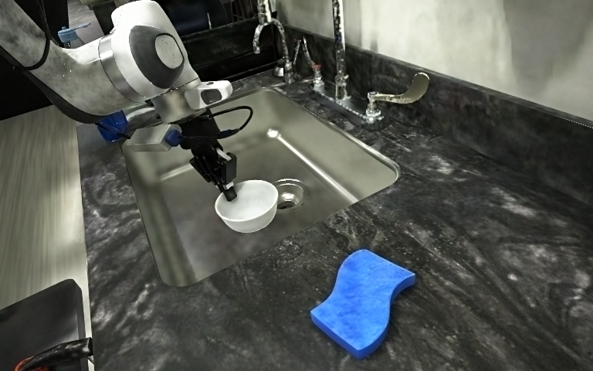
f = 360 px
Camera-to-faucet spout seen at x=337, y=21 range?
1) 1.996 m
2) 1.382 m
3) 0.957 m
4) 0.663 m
4)
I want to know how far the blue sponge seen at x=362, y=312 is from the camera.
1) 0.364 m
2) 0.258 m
1)
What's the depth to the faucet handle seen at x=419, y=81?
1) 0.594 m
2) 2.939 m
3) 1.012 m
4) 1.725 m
1)
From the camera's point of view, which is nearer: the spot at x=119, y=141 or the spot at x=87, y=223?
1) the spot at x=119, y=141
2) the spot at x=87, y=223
2)
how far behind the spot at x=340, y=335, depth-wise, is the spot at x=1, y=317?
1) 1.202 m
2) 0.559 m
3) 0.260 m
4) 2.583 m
3)
